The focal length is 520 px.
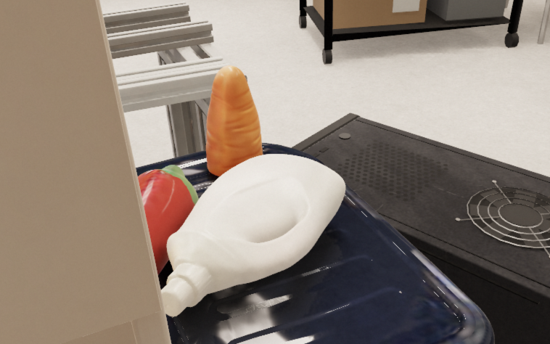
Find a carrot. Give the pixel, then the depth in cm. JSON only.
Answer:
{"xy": [228, 139], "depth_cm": 26.3}

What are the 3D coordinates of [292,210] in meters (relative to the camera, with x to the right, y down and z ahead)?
(0.007, 0.015, 0.208)

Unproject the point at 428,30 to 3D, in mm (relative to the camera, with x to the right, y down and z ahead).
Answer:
(549, -505, 1872)

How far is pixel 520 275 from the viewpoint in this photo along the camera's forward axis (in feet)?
1.537

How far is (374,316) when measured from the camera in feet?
0.635

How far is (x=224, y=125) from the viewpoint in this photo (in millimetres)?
261

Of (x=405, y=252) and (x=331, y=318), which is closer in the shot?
(x=331, y=318)

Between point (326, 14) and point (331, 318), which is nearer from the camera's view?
point (331, 318)

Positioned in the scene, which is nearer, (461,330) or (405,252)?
(461,330)

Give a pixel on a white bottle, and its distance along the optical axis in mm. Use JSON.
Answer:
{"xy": [256, 242], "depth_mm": 199}

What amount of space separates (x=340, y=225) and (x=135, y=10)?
0.443m

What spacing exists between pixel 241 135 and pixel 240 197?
0.065 meters

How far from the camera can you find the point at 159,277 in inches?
8.47

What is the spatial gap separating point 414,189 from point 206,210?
1.418 ft

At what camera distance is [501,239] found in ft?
1.663

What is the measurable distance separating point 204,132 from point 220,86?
25.7cm

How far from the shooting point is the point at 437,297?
0.658 feet

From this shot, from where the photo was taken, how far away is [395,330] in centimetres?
18.8

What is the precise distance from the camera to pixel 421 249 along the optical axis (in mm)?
518
